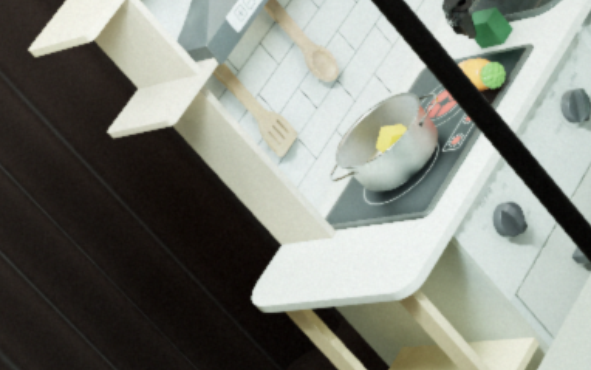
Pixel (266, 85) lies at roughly 2.64 meters from the camera.
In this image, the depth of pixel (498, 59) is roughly 2.63 meters.
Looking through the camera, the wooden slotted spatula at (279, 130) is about 2.61 meters away.
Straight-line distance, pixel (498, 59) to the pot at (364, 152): 0.19 meters.
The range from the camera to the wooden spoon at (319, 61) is 2.67 meters.
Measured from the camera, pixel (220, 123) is 2.51 meters away.
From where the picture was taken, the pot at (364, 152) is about 2.63 meters away.
